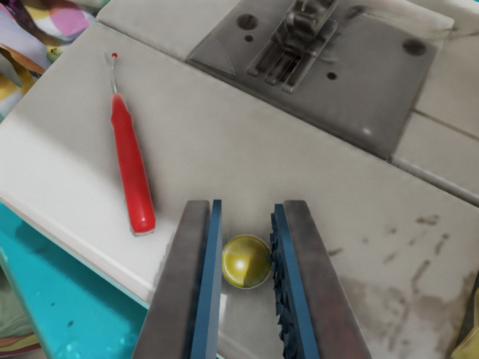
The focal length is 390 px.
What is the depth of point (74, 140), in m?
0.14
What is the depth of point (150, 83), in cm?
15.1
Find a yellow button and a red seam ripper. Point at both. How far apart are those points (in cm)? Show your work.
Yellow button: pixel (253, 268), depth ~ 10.5 cm
Red seam ripper: pixel (128, 154), depth ~ 13.0 cm
Offset across the image ~ 5.2 cm
Depth offset = 13.0 - 10.5 = 2.5 cm
Total distance = sqrt(offset across the image**2 + depth offset**2) = sqrt(5.2**2 + 2.5**2) = 5.8 cm
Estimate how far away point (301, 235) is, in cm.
8.4
